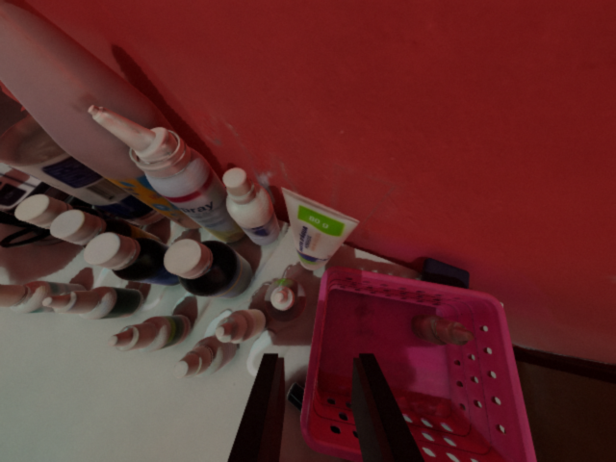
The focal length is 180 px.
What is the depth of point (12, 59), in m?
0.09
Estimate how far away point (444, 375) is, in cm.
18.2
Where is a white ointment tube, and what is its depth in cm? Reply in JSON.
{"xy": [320, 245], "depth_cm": 14.4}
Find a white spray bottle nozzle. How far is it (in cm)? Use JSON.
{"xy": [142, 141], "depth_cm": 11.3}
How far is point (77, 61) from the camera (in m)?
0.10
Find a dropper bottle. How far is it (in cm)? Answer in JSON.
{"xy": [251, 318], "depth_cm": 15.7}
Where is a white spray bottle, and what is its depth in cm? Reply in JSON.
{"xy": [191, 187], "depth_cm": 13.8}
